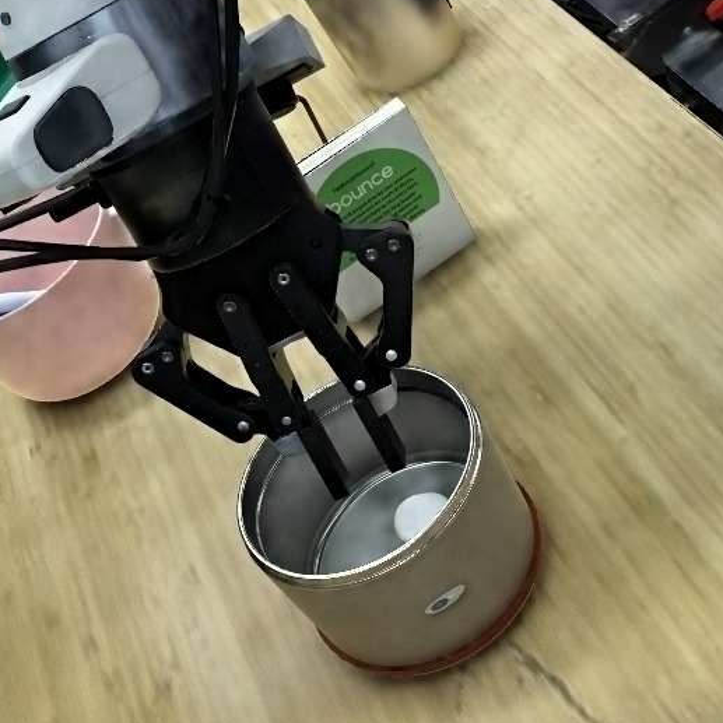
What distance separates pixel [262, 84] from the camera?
Approximately 64.6 centimetres.
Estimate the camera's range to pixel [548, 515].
It's about 66.8 centimetres away.
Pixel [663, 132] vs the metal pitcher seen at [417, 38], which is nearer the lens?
That would be pixel [663, 132].
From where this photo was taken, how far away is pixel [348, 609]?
Around 60.0 centimetres.
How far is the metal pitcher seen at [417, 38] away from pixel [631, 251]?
That's roughly 25.5 centimetres.
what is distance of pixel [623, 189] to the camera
79.6 centimetres from the camera.
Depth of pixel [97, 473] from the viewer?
Close to 83.6 centimetres.
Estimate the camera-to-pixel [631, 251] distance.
Its depth is about 76.1 centimetres.
